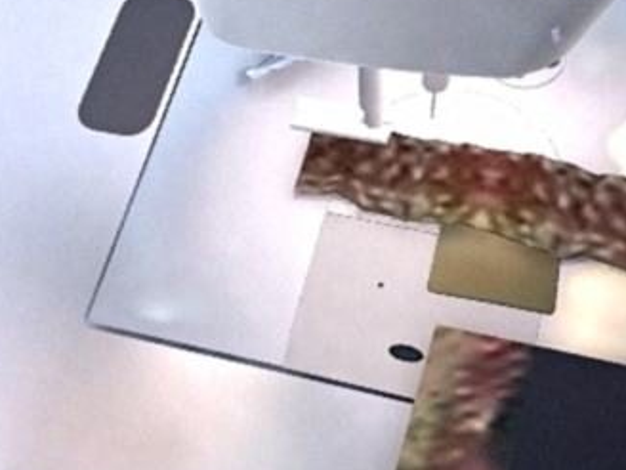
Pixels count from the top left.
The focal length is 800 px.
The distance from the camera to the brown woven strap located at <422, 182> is twenty-three centimetres.
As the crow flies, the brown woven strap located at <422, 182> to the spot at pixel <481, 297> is four centimetres.
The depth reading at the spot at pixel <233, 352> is twenty-one centimetres.
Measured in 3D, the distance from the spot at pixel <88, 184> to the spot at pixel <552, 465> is fifteen centimetres.
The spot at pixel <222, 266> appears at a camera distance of twenty-three centimetres.
